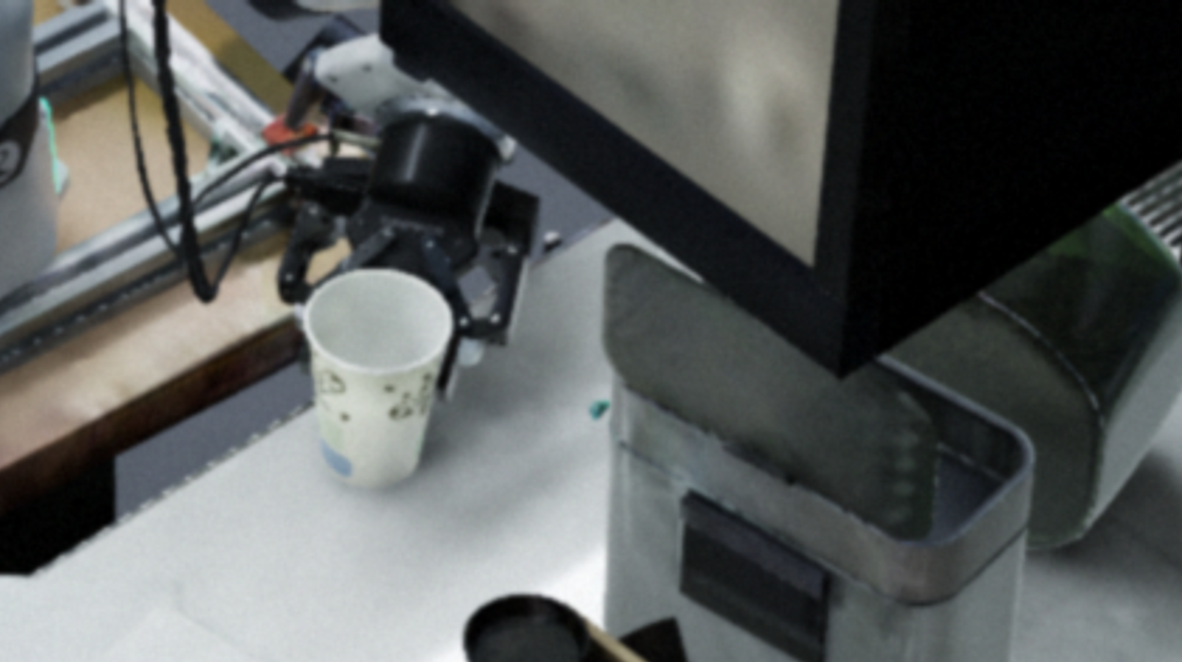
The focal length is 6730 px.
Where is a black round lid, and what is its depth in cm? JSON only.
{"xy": [526, 635], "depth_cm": 375.0}
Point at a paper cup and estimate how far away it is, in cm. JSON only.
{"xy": [383, 354], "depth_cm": 411.6}
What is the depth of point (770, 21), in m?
3.223
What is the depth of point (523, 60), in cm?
340.3
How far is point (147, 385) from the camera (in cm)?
437.4
